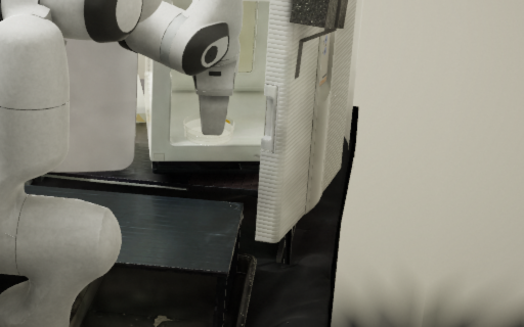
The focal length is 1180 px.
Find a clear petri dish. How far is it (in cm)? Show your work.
Location: (219, 142)
Edge pixels: (185, 138), (232, 139)
Size in the image = √((232 - 185)² + (139 - 138)²) = 47 px
True size ≈ 8.7 cm
Distance = focal length × true size / size in the image = 1180 × 8.7 / 47 = 218.4 cm
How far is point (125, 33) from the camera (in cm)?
153.4
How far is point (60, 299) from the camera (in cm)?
158.7
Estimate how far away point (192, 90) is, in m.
2.399
